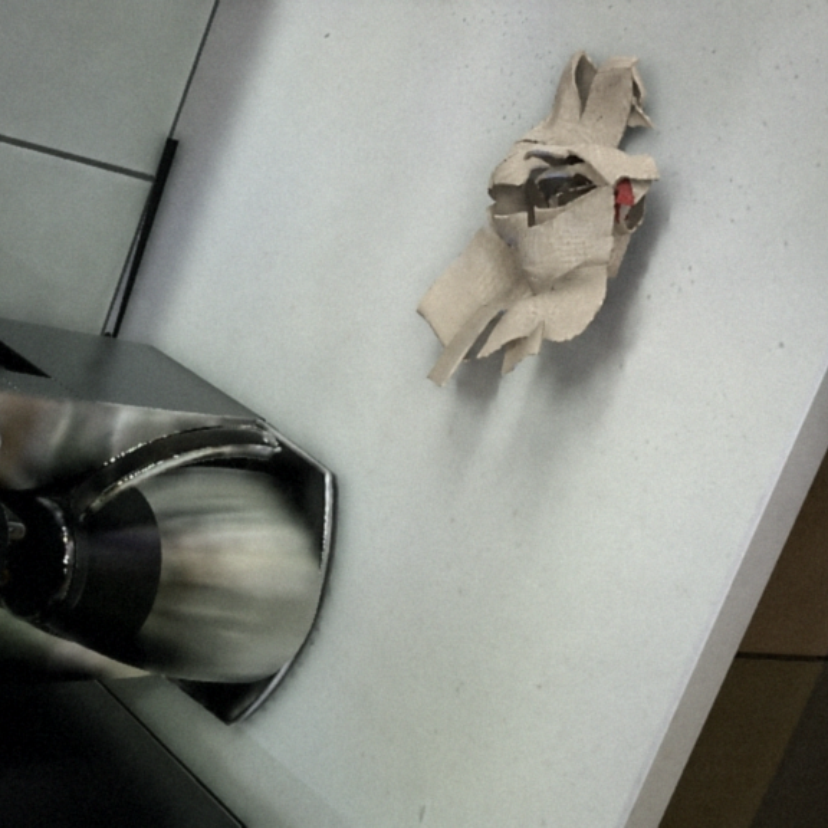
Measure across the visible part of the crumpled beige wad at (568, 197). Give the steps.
Physical size ≈ 20.5 cm
Edge pixels: (479, 359), (638, 73)
Size in the image = √((638 - 479)² + (359 - 73)²) = 327 px
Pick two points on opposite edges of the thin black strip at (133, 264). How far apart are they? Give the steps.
Physical size ≈ 16.9 cm
Edge pixels: (112, 334), (173, 138)
Size in the image = √((173 - 112)² + (334 - 138)²) = 205 px
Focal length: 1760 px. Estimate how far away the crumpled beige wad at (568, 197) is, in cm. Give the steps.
Distance = focal length × physical size / size in the image = 1760 × 20.5 / 327 = 110.3 cm
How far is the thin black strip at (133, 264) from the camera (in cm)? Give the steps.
Distance = focal length × physical size / size in the image = 1760 × 16.9 / 205 = 145.1 cm
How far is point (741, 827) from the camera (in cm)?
118.9
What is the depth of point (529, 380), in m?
1.13
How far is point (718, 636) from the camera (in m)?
1.02
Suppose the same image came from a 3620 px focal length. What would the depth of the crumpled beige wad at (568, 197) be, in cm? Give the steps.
Distance = focal length × physical size / size in the image = 3620 × 20.5 / 327 = 226.9 cm
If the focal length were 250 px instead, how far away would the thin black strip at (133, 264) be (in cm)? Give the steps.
Distance = focal length × physical size / size in the image = 250 × 16.9 / 205 = 20.6 cm
